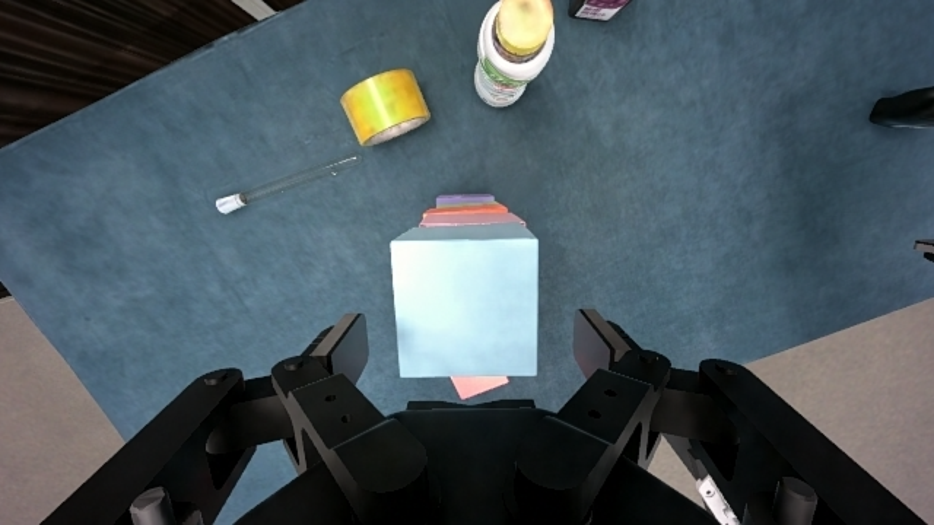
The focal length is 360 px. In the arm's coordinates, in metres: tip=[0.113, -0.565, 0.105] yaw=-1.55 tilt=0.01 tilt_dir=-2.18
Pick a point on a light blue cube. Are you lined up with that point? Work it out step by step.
Light blue cube: at (466, 312)
Where the gripper would land: (469, 311)
Offset right in the picture ≈ -0.001 m
Offset up in the picture ≈ -0.001 m
Picture right, in the arm's axes = (cos(yaw), sin(yaw)) = (cos(-1.55), sin(-1.55)) = (0.021, -1.000)
Picture up, in the arm's axes = (-sin(yaw), cos(yaw)) = (1.000, 0.021)
Move = offset right × picture right + offset up × picture up = -0.001 × (0.021, -1.000) + (-0.001) × (1.000, 0.021) = (-0.001, 0.001) m
New position = tip + move = (0.113, -0.565) + (-0.001, 0.001) = (0.112, -0.564) m
Length of the move = √((-0.001)² + 0.001²) = 0.001 m
Lined up (within 0.02 m)? 0.001 < 0.02, so yes
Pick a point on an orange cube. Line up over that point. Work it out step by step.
Orange cube: at (504, 210)
Where the gripper would land: (469, 311)
Offset right in the picture ≈ 0.031 m
Offset up in the picture ≈ 0.031 m
Picture right, in the arm's axes = (cos(yaw), sin(yaw)) = (cos(-1.55), sin(-1.55)) = (0.021, -1.000)
Picture up, in the arm's axes = (-sin(yaw), cos(yaw)) = (1.000, 0.021)
Move = offset right × picture right + offset up × picture up = 0.031 × (0.021, -1.000) + 0.031 × (1.000, 0.021) = (0.032, -0.030) m
New position = tip + move = (0.113, -0.565) + (0.032, -0.030) = (0.145, -0.595) m
Length of the move = √(0.032² + (-0.030)²) = 0.044 m
Lined up to begin with (within 0.02 m)? 0.044 ≥ 0.02, so no
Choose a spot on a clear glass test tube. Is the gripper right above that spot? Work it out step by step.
Clear glass test tube: at (355, 158)
Where the gripper would land: (469, 311)
Offset right in the picture ≈ -0.142 m
Offset up in the picture ≈ 0.081 m
Picture right, in the arm's axes = (cos(yaw), sin(yaw)) = (cos(-1.55), sin(-1.55)) = (0.021, -1.000)
Picture up, in the arm's axes = (-sin(yaw), cos(yaw)) = (1.000, 0.021)
Move = offset right × picture right + offset up × picture up = -0.142 × (0.021, -1.000) + 0.081 × (1.000, 0.021) = (0.078, 0.144) m
New position = tip + move = (0.113, -0.565) + (0.078, 0.144) = (0.191, -0.421) m
Length of the move = √(0.078² + 0.144²) = 0.164 m
Lined up (within 0.02 m)? 0.164 ≥ 0.02, so no
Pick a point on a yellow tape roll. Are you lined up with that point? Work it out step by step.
Yellow tape roll: at (372, 98)
Where the gripper would land: (469, 311)
Offset right in the picture ≈ -0.096 m
Offset up in the picture ≈ 0.139 m
Picture right, in the arm's axes = (cos(yaw), sin(yaw)) = (cos(-1.55), sin(-1.55)) = (0.021, -1.000)
Picture up, in the arm's axes = (-sin(yaw), cos(yaw)) = (1.000, 0.021)
Move = offset right × picture right + offset up × picture up = -0.096 × (0.021, -1.000) + 0.139 × (1.000, 0.021) = (0.137, 0.099) m
New position = tip + move = (0.113, -0.565) + (0.137, 0.099) = (0.250, -0.466) m
Length of the move = √(0.137² + 0.099²) = 0.169 m
Lined up (within 0.02 m)? 0.169 ≥ 0.02, so no
